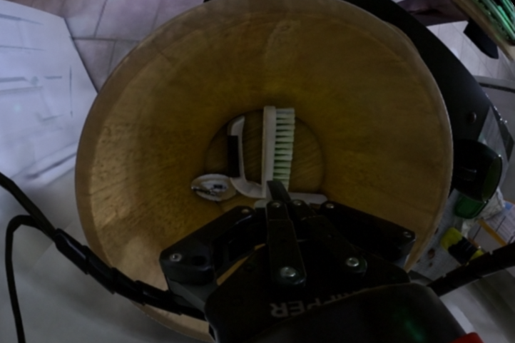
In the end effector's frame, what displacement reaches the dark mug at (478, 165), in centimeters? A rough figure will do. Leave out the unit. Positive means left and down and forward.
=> -36, -2, +3
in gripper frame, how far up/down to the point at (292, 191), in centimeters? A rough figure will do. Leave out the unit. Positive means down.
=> +5
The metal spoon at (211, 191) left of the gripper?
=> yes
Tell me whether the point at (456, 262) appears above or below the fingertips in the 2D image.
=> below
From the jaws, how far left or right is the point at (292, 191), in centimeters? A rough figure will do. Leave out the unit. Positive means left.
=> -5
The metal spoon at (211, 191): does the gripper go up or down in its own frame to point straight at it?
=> down
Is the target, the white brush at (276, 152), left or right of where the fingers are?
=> right
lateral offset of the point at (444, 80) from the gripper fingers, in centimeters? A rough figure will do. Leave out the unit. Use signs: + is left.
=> -33
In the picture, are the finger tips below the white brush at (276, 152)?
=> yes
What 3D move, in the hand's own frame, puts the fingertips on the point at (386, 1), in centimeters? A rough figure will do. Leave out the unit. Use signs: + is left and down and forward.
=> -19, -24, +11
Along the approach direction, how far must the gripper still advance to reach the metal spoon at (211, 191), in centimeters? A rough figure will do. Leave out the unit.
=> 9
